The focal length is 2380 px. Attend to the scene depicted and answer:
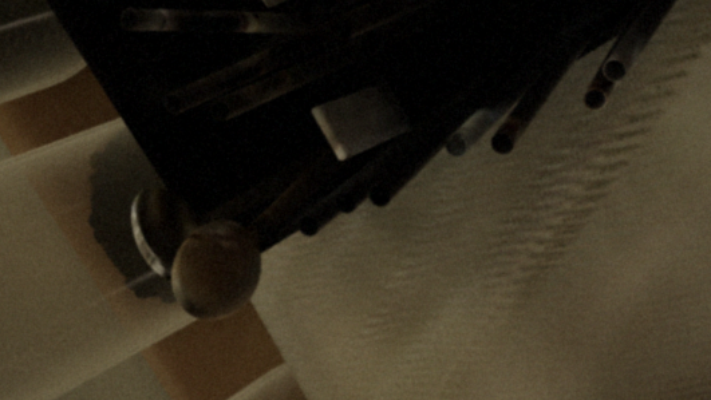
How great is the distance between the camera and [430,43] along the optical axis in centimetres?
80.3

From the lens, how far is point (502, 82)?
2.501 feet

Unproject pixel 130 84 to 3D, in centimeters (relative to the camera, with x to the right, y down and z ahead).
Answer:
(-7.7, -4.0, 81.7)

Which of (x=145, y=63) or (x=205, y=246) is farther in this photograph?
(x=145, y=63)

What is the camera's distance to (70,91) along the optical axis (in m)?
1.16

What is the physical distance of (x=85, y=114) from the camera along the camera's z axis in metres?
1.16

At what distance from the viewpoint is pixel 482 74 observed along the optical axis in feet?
2.66

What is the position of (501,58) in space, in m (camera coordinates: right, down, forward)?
(0.051, -0.050, 0.832)

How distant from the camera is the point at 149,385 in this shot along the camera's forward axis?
122.1cm

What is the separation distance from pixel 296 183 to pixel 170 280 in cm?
7.6

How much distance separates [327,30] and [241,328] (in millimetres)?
430

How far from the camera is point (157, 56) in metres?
0.84

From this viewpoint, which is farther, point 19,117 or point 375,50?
point 19,117

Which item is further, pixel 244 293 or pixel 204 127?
pixel 204 127

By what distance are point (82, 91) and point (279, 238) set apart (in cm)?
38.9

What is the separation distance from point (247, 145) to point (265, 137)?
1.6 cm

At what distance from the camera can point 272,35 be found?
30.73 inches
